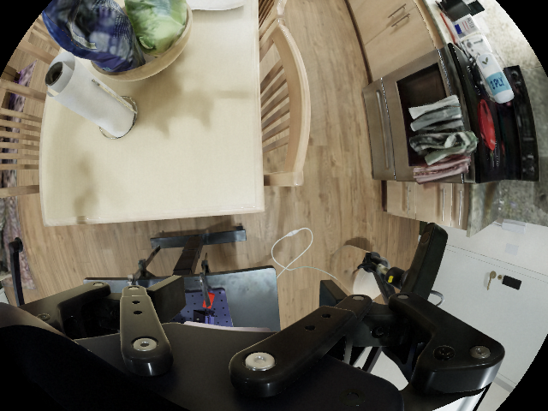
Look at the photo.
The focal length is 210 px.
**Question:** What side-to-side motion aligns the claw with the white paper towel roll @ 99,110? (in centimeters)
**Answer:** left by 33

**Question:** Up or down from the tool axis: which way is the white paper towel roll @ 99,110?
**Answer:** up

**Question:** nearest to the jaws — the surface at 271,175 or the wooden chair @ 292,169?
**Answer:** wooden chair @ 292,169

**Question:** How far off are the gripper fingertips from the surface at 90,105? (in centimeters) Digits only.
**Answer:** 42

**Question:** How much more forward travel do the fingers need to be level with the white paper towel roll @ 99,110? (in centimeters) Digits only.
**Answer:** 12

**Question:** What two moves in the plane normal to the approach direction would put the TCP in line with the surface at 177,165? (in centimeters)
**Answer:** left by 23, up by 19

